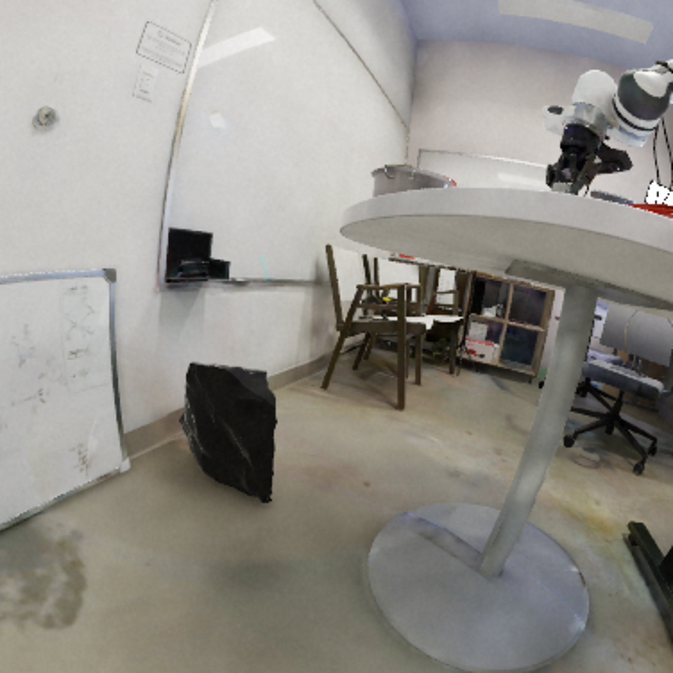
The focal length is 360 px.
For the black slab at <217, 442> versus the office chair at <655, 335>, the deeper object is the office chair.
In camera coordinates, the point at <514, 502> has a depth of 621 mm.
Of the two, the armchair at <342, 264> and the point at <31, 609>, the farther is the armchair at <342, 264>.
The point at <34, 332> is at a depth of 644 mm.
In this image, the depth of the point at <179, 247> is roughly 1054 mm.
